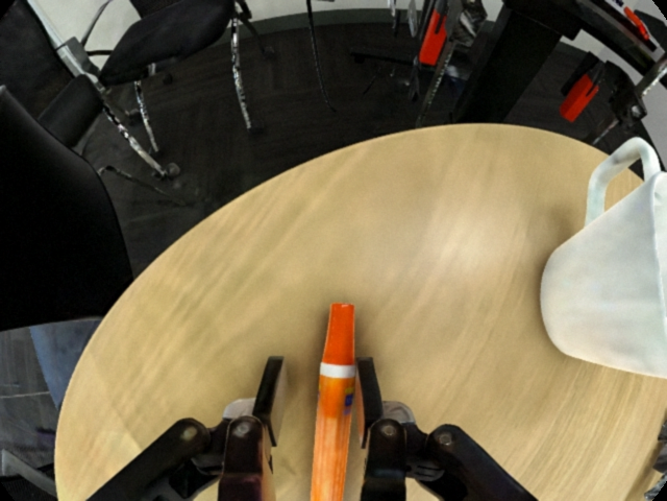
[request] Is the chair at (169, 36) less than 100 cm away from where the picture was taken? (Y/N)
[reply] Y
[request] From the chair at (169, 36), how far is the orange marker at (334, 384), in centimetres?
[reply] 95.1
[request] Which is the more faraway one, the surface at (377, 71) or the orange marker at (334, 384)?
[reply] surface at (377, 71)
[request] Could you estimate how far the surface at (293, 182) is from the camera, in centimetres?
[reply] 15.2
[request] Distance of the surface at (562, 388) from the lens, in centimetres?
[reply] 11.8
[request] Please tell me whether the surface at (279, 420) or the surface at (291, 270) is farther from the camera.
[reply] surface at (291, 270)
